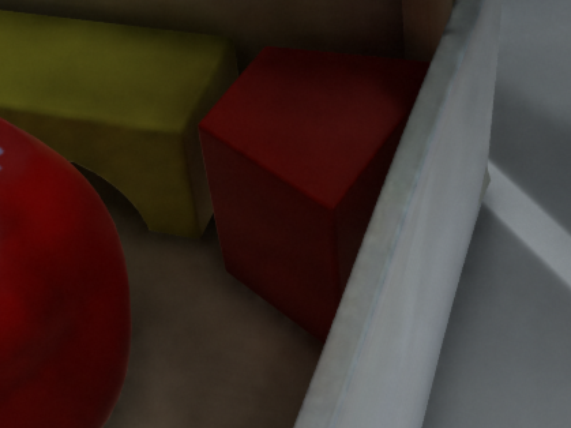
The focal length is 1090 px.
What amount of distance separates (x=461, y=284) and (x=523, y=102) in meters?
0.057

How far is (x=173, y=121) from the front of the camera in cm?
19.8

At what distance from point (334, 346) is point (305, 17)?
0.317ft

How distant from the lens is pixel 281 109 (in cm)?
18.4

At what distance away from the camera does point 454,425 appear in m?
0.189

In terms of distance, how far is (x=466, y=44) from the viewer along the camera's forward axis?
0.535 feet

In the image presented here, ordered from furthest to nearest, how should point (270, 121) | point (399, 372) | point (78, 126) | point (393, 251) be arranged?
point (78, 126) → point (270, 121) → point (399, 372) → point (393, 251)

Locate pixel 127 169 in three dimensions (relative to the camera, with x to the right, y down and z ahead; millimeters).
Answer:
(-30, -8, 208)

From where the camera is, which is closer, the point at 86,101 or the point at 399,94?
the point at 399,94

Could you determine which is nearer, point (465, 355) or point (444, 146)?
point (444, 146)

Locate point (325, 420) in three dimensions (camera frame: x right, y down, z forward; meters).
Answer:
(0.004, 0.022, 0.118)

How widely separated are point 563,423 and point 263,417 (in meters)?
0.052

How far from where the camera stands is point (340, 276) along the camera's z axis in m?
0.179

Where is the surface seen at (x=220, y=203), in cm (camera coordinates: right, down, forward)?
(-1.2, -0.2, 19.4)

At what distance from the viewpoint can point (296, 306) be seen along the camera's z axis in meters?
0.195

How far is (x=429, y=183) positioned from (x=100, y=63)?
3.33 inches

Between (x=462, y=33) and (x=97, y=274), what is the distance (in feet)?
0.217

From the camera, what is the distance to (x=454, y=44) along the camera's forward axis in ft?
0.534

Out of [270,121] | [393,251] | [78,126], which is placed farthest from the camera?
[78,126]

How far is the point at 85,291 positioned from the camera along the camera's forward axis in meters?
0.160

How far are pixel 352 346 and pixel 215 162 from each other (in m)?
0.069

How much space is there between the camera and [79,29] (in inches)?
8.72

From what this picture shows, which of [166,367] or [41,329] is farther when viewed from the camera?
[166,367]
